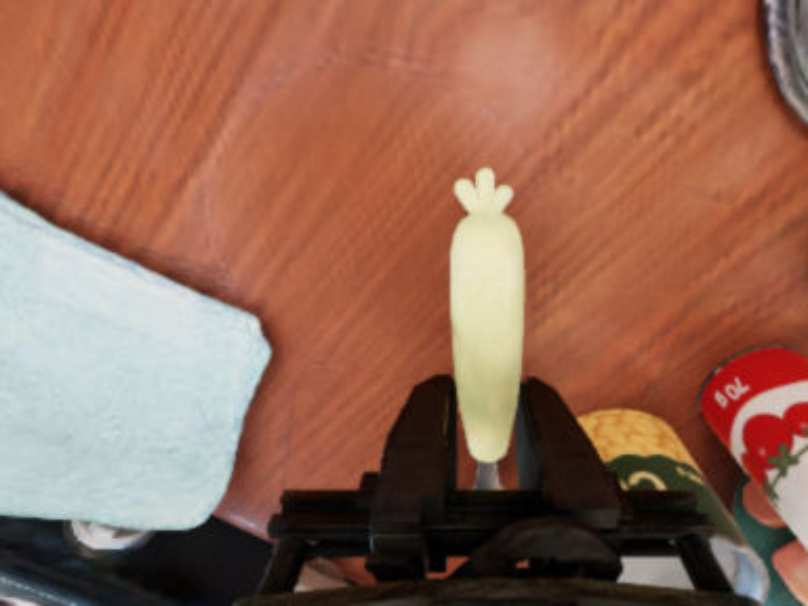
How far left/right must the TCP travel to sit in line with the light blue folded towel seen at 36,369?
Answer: 6.2 in left
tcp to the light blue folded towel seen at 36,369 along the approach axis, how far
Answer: around 0.4 in
